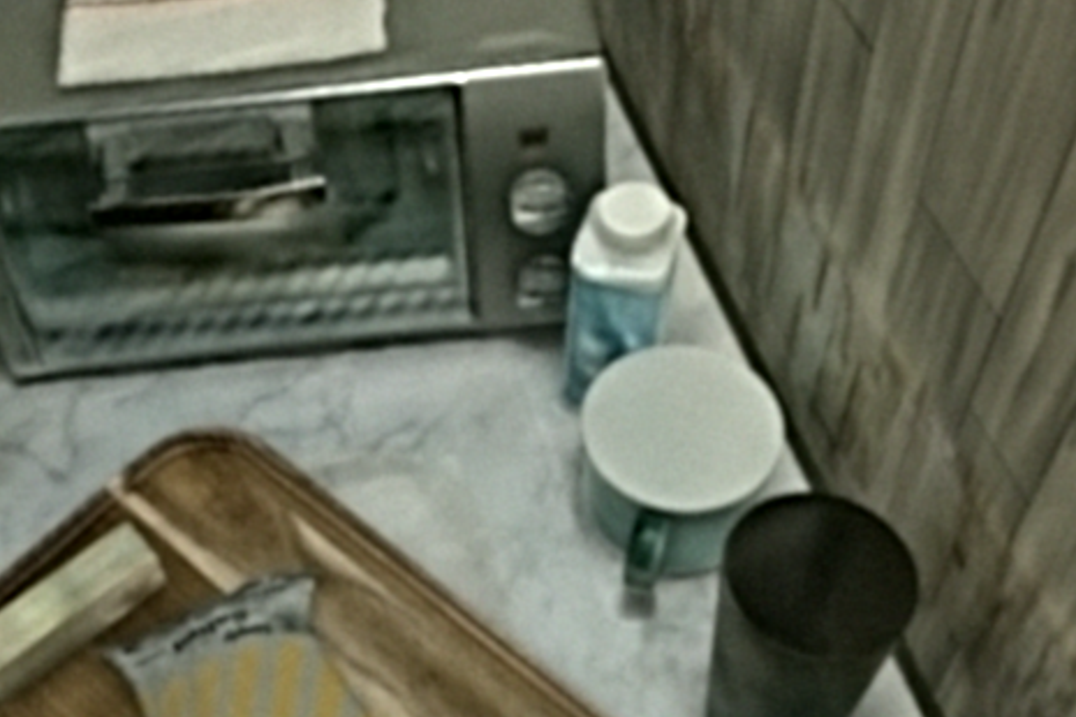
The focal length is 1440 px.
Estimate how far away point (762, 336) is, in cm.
93.2
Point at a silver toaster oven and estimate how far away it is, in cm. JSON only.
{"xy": [93, 255], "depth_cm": 88.7}
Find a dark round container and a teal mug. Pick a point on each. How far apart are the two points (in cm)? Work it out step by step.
Dark round container: at (845, 565), depth: about 71.4 cm
Teal mug: at (690, 433), depth: about 81.0 cm
Gap in the image plane: about 8.0 cm
Depth gap = 81.0 - 71.4 = 9.6 cm
Distance = sqrt(gap in the image plane^2 + depth gap^2) = sqrt(8.0^2 + 9.6^2) = 12.5 cm
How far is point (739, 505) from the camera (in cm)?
79.6
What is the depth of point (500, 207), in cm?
87.1
